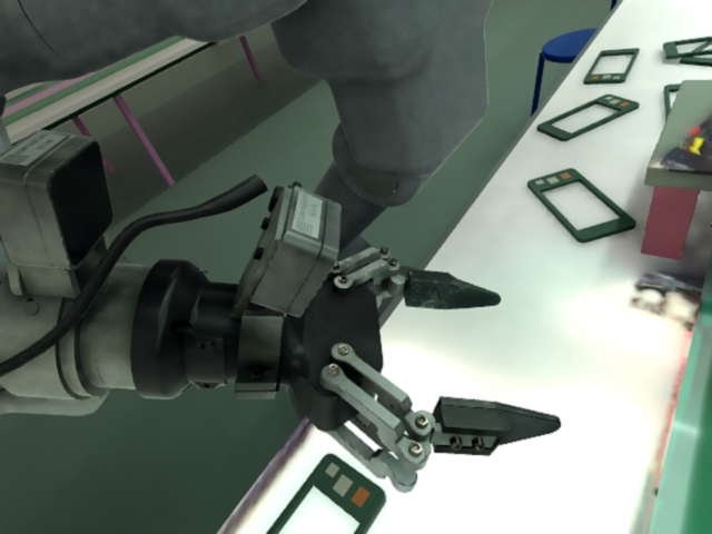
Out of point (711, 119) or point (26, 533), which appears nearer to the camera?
point (711, 119)

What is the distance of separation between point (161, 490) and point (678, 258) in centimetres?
143.0

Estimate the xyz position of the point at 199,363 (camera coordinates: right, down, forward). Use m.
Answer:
(-0.071, 0.044, 0.197)

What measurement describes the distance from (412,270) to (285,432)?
121.2 centimetres

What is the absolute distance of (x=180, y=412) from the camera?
1508 millimetres

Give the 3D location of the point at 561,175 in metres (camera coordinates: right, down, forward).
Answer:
(0.324, -0.145, 0.678)

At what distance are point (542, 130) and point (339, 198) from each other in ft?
1.312

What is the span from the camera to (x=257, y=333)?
0.191 metres

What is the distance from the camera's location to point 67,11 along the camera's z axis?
35.0 cm

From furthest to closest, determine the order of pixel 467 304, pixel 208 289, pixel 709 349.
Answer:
pixel 709 349 > pixel 467 304 > pixel 208 289

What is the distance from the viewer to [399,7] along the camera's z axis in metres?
0.411

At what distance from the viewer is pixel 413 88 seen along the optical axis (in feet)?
1.652

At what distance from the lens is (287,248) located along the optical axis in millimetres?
158

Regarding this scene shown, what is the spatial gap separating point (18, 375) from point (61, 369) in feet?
0.055

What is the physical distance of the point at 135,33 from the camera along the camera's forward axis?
14.65 inches

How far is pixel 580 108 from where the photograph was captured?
81.7 centimetres

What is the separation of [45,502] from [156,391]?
1651mm

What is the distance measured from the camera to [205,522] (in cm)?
119.7

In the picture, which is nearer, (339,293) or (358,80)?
(339,293)

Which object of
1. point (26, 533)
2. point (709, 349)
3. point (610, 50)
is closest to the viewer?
point (709, 349)

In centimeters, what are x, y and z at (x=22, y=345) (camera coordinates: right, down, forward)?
(-13.7, 3.2, 17.7)

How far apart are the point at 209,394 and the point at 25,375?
1462 mm
